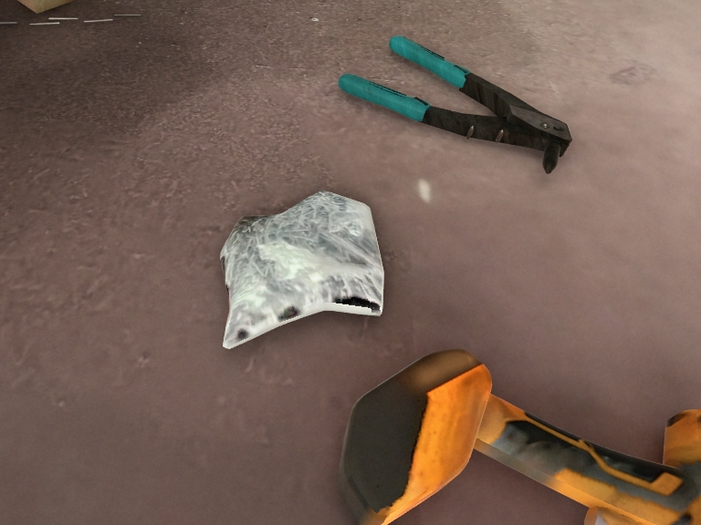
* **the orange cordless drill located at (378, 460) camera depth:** 28.0 centimeters
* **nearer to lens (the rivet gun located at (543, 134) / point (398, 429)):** Point (398, 429)
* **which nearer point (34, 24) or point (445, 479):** Point (445, 479)
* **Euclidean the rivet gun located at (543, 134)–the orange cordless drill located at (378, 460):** 39.8 centimeters
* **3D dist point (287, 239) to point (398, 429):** 18.1 centimeters
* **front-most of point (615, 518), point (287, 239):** Point (615, 518)
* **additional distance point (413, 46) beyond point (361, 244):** 19.8 centimeters
